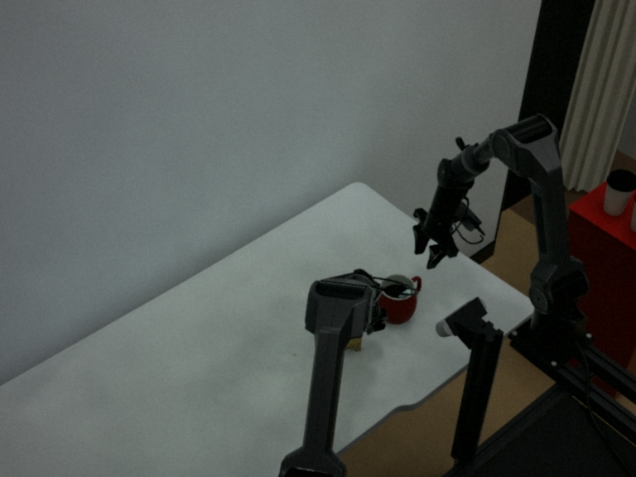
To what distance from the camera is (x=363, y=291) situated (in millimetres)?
1248

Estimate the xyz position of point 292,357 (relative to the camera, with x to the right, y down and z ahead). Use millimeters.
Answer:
(-54, 253, 1733)

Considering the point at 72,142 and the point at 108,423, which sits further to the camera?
the point at 108,423

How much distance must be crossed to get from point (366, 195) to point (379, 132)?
180 millimetres

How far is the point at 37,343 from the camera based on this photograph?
1.723m

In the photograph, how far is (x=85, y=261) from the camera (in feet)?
5.547

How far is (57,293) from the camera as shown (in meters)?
1.686

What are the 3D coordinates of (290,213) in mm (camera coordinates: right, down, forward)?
(-71, -64, 2078)

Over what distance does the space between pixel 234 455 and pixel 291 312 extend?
0.374 meters

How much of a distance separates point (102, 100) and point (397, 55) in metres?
0.821

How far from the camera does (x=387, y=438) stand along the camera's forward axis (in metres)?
2.485

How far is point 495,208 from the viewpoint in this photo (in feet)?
9.426

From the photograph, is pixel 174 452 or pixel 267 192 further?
pixel 267 192

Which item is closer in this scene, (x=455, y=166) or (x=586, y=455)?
(x=586, y=455)

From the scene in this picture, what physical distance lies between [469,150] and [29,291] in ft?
2.994

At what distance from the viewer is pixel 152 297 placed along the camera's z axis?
1894 millimetres

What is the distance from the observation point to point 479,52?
2.272 m

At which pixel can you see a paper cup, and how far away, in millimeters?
[627, 181], 2221 millimeters
